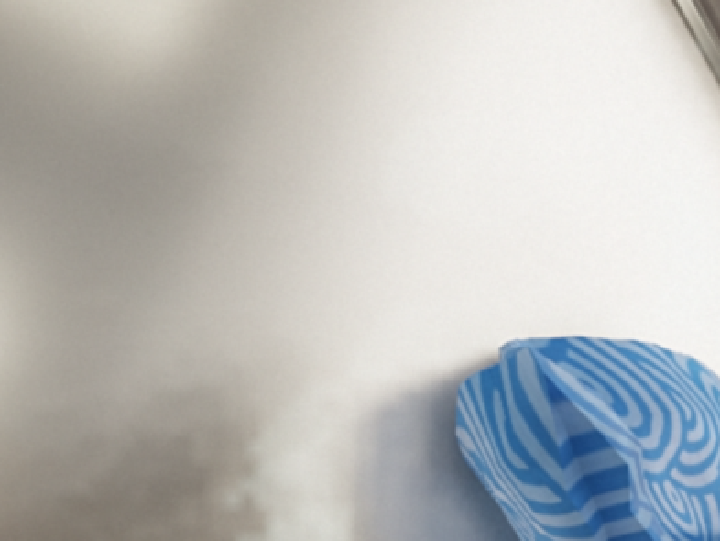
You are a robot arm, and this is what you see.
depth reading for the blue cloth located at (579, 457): 8.4 in.
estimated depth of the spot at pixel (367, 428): 8.9 in.
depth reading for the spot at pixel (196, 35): 9.1 in.
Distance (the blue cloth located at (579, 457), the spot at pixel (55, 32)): 5.2 in.
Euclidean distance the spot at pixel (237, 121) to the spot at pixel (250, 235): 1.0 in.
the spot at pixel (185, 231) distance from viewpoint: 8.5 in.
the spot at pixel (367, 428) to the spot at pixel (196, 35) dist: 3.6 in.
